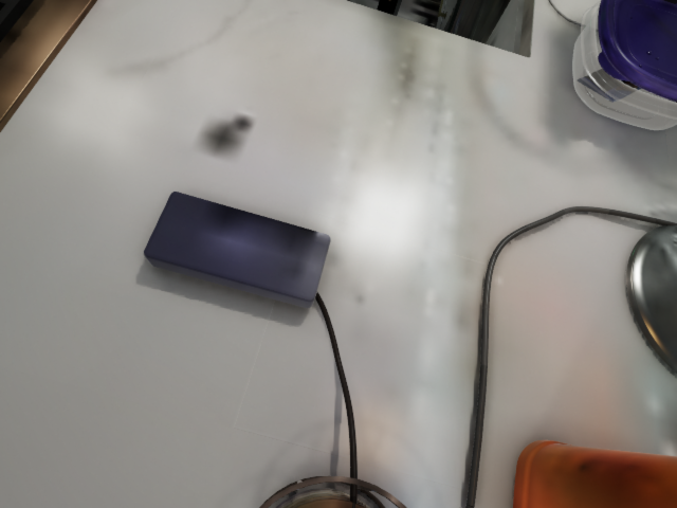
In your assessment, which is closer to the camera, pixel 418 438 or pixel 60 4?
pixel 418 438

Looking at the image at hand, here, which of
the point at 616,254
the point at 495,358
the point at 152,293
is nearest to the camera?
the point at 152,293

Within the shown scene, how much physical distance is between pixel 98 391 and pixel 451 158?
0.393 meters

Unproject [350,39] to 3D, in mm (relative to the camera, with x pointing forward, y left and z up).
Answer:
(482, -15, 256)

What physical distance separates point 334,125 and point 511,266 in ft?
0.765

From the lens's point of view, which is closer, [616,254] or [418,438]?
[418,438]

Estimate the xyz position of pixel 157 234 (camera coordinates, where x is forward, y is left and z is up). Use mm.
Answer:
(329, 148, 16)

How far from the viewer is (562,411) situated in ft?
1.165

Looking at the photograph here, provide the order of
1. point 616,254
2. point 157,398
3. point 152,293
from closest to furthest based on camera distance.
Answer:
point 157,398
point 152,293
point 616,254

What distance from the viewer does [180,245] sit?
328 mm

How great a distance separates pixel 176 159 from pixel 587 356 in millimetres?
433

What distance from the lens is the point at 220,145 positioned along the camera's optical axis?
1.317 feet

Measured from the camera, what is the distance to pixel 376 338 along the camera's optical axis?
0.354 meters

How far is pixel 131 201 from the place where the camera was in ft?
1.200

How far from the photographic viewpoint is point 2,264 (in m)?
0.330

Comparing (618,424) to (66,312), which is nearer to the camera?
(66,312)

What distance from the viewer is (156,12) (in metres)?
0.452

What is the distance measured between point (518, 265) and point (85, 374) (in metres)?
0.395

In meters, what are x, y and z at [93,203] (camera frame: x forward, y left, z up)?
(0.360, 0.219, 0.045)

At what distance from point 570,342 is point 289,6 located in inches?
19.05

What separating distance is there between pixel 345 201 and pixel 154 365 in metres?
0.222

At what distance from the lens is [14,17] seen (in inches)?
15.26

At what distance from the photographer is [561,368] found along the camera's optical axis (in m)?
0.370
